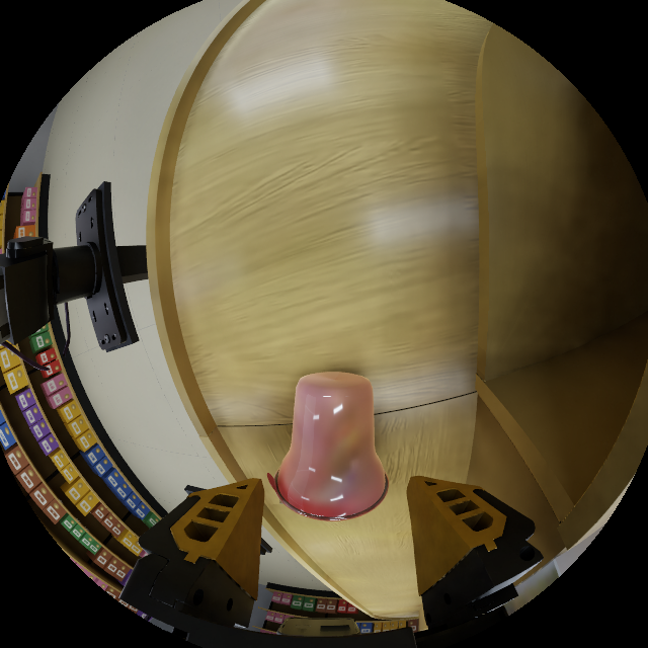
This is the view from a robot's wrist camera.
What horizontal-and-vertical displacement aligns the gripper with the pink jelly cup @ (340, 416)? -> right: 0.003 meters, up: 0.025 meters
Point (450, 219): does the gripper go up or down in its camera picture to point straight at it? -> up
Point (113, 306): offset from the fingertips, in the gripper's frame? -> left: 0.242 meters, up: 0.084 meters, forward: 0.112 meters
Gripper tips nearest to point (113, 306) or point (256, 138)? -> point (256, 138)
